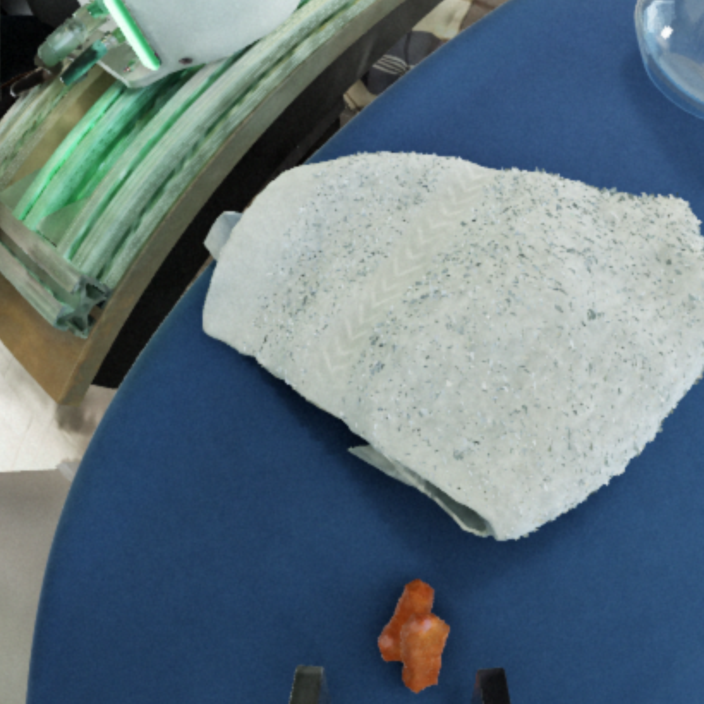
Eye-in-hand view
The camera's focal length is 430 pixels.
Question: depth from camera for the white towel seen at (519,297)
Use m. Reply in plain English.
Answer: It's 0.093 meters away.

Question: Can you tell me whether the point at (35,500) or the point at (352,67) is closer to the camera? Reply in plain English.
Answer: The point at (352,67) is closer.

Question: Who is nearer to the camera, the point at (452,30) or the point at (354,461)? Reply in plain English.
Answer: The point at (354,461) is nearer.

Question: So how far away from us is the point at (649,579) in this picture, in m? Reply in plain English.
Answer: I'd estimate 0.114 meters.

Question: Depth check: is the point at (47,181) in front of the point at (524,213) from the camera's point of view?
Answer: No.

Question: what's the real distance the point at (47,181) to the point at (354,461)
Use m. Reply in plain English.
Answer: roughly 0.304 meters

